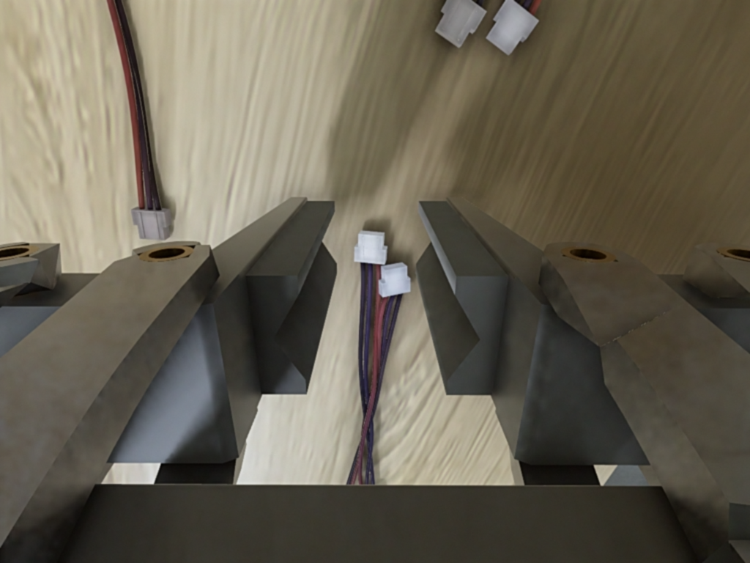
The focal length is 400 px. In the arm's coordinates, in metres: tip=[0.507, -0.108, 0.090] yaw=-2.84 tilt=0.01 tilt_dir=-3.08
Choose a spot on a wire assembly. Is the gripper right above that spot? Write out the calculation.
Wire assembly: pixel (367, 243)
Spot straight below the gripper: (376, 223)
Error right in the picture ~ -0.003 m
Error up in the picture ~ -0.005 m
Picture right, in the arm's axes = (cos(yaw), sin(yaw)) = (cos(-2.84), sin(-2.84)) = (-0.955, -0.297)
Picture up, in the arm's axes = (-sin(yaw), cos(yaw)) = (0.297, -0.955)
Move = error right * picture right + error up * picture up = -0.003 * (-0.955, -0.297) + (-0.005) * (0.297, -0.955) = (0.001, 0.006) m
New position = tip + move = (0.507, -0.108) + (0.001, 0.006) = (0.508, -0.102) m
Length of the move = sqrt(0.001**2 + 0.006**2) = 0.006 m
Lined up (within 0.02 m)? 0.006 < 0.02, so yes
